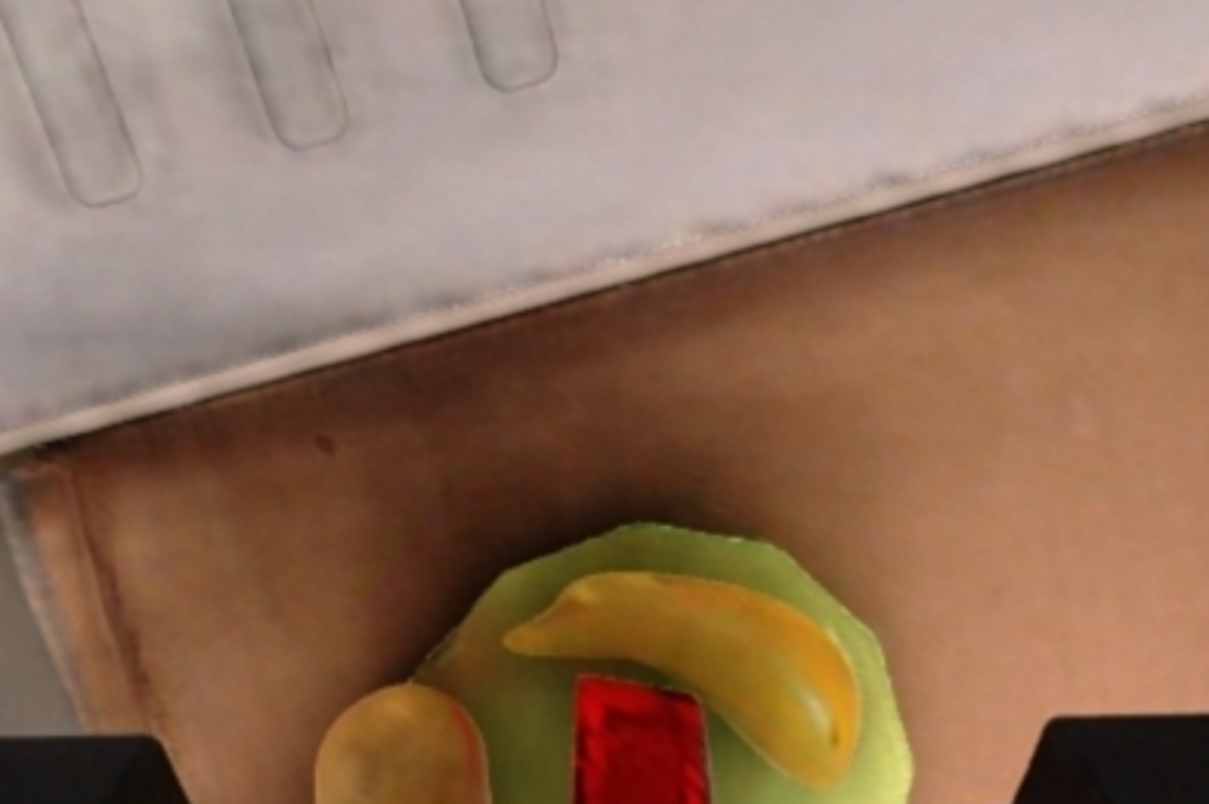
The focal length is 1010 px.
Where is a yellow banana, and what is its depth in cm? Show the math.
Location: (762, 638)
Endpoints: (566, 588), (859, 724)
Apparent span = √((859 − 566)² + (724 − 588)²) = 323 px
Real span ≈ 5.4 cm
Depth = focal length × real span ÷ apparent span = 1010 × 5.4 ÷ 323 = 16.9 cm
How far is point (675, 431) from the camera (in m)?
0.184
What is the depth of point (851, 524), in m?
0.185
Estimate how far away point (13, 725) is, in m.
0.160
